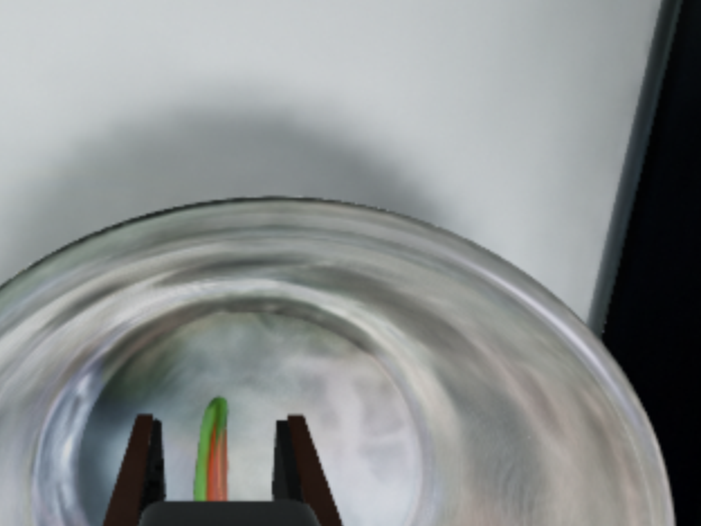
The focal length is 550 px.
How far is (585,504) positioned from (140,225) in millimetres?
148

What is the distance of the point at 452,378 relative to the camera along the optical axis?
196 mm

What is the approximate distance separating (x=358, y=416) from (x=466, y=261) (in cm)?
9.6

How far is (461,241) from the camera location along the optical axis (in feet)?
0.447

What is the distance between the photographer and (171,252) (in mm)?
124

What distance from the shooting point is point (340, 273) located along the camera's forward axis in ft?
0.526

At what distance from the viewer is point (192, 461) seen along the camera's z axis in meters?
0.196

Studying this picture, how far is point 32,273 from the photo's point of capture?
0.111 meters

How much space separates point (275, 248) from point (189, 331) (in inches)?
2.70

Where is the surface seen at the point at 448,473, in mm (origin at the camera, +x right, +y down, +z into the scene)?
(33, 80, 216)

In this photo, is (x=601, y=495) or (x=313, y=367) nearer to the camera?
(x=601, y=495)

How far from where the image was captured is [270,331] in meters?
0.196

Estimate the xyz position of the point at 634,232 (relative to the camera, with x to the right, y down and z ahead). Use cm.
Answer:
(9.9, -0.9, 23.8)

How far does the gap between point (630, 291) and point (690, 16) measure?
97mm

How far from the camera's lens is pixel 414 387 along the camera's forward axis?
211mm

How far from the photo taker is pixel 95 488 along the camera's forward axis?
0.188 meters

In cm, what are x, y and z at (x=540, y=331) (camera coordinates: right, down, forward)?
(4.2, 1.7, 14.6)

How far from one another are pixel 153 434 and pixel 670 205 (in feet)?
0.676
